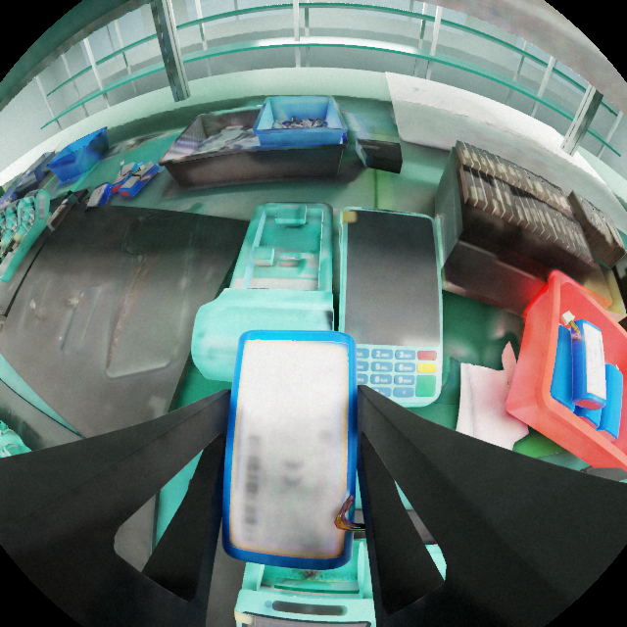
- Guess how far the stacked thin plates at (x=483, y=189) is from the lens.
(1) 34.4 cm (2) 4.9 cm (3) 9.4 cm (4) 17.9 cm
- 4
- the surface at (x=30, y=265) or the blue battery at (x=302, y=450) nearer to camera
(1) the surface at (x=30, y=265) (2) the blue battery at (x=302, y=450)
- 2
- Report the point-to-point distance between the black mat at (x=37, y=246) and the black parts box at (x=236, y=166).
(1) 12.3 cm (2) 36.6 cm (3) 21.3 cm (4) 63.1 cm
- 2
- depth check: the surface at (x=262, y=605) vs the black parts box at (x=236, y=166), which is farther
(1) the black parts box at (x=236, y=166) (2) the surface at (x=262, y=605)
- 1
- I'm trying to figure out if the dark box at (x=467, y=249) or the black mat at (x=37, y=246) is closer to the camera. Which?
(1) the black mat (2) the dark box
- 2
